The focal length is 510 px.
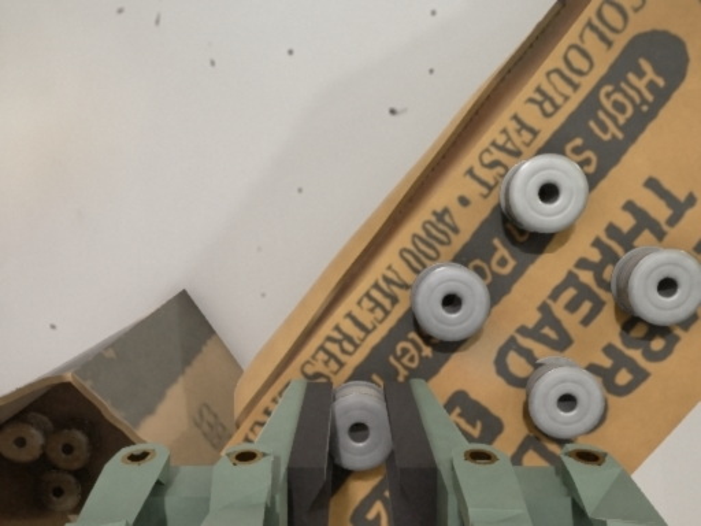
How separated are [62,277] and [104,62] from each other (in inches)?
4.19

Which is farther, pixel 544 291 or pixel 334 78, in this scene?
pixel 334 78

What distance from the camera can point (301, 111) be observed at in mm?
247

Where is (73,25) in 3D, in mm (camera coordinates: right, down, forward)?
(-131, -112, 242)

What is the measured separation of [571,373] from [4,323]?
26.1cm

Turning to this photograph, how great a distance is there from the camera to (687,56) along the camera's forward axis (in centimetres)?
15.0

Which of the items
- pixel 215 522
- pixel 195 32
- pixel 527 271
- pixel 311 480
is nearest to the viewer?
pixel 215 522

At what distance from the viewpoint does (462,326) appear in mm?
147

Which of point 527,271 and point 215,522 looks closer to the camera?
point 215,522

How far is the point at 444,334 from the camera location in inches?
5.79

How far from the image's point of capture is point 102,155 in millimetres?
249

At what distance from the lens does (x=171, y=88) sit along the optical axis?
9.66 inches

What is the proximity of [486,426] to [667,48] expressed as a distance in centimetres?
12.5

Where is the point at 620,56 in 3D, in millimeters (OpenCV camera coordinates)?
(80, -61, 152)

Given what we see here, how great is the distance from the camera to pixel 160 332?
211mm

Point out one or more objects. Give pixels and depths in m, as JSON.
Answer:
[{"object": "gray bobbin", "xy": [651, 277], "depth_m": 0.144}]

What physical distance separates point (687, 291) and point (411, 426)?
90mm

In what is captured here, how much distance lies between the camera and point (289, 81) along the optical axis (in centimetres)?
24.6
